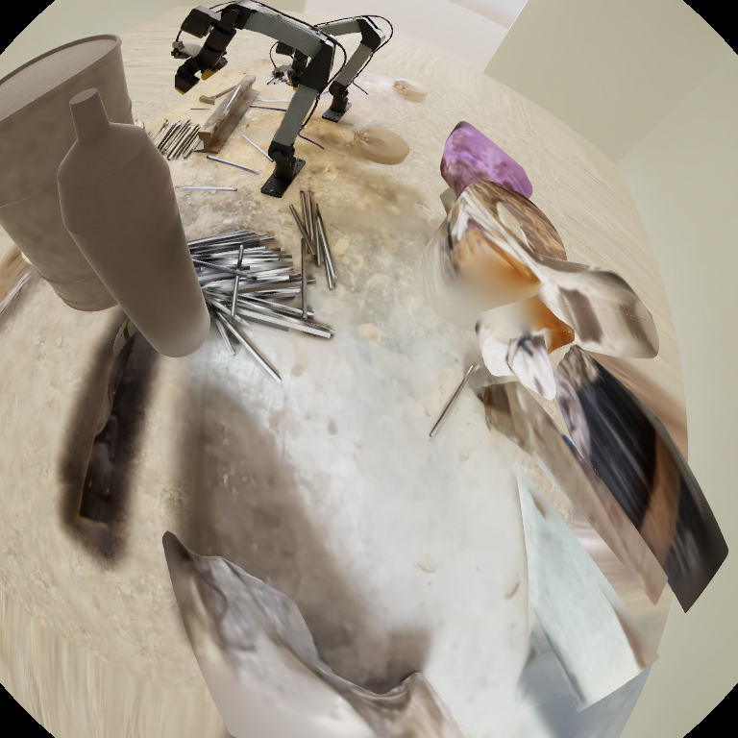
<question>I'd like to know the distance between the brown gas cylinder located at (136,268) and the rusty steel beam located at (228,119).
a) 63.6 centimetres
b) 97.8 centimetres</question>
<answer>b</answer>
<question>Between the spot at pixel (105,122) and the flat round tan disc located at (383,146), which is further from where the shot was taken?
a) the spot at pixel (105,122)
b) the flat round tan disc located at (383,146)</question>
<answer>b</answer>
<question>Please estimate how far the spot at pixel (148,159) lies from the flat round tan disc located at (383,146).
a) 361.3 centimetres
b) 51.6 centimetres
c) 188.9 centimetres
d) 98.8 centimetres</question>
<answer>d</answer>
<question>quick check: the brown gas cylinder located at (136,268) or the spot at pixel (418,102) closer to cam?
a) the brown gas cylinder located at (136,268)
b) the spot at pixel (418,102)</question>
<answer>a</answer>
